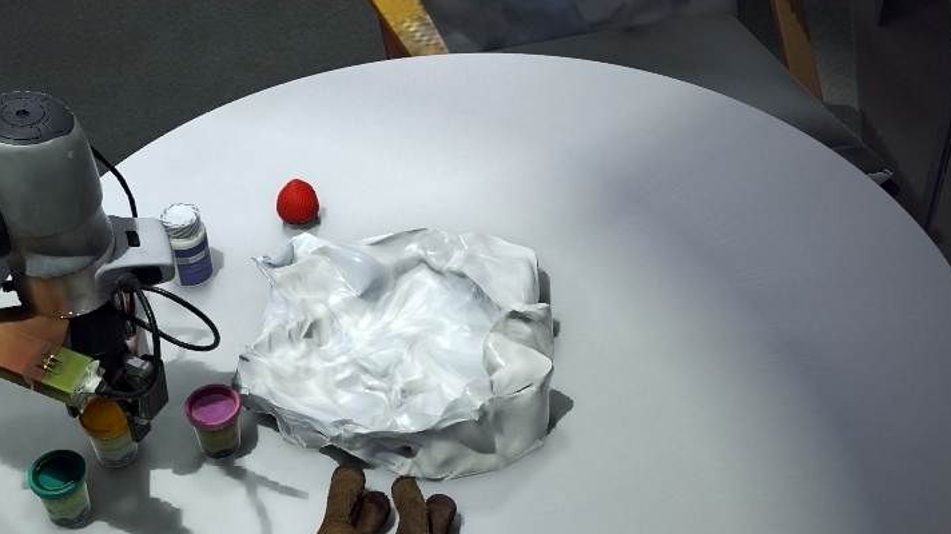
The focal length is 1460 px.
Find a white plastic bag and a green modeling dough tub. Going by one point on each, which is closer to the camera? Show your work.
White plastic bag: at (461, 334), depth ≈ 145.1 cm
Green modeling dough tub: at (59, 513), depth ≈ 128.2 cm
Comparison: 128.2 < 145.1
Closer to the camera: green modeling dough tub
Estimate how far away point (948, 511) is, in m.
1.258
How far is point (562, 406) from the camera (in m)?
1.374
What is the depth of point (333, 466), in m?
1.335
